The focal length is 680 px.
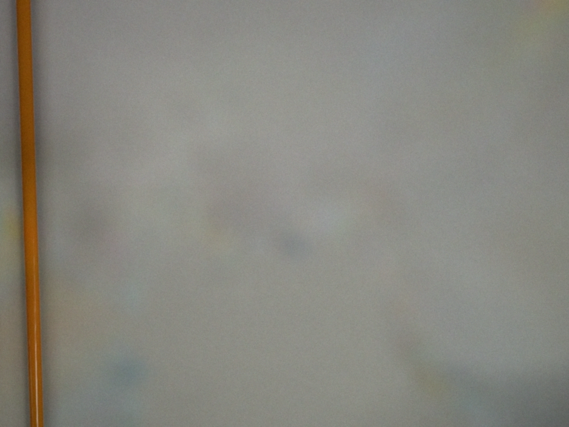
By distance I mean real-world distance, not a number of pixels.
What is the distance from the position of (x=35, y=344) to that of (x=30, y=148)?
61 mm

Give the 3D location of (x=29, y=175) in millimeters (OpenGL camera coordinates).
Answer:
(-78, 12, -207)

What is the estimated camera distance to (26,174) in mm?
206

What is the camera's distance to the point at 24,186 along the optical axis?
0.207m

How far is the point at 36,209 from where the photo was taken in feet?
0.689

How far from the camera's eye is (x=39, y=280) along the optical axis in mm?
213

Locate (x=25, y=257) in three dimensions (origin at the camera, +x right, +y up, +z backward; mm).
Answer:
(-80, -13, -210)

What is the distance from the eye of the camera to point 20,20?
0.659 ft

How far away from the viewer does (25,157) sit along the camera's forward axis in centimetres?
20.6

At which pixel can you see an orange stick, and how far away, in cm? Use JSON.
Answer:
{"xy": [33, 271], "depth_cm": 21.0}

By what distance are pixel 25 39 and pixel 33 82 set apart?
13 millimetres

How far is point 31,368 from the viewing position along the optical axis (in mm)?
214

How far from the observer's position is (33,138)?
0.206 m

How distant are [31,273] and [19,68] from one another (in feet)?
0.204

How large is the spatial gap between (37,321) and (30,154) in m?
0.052
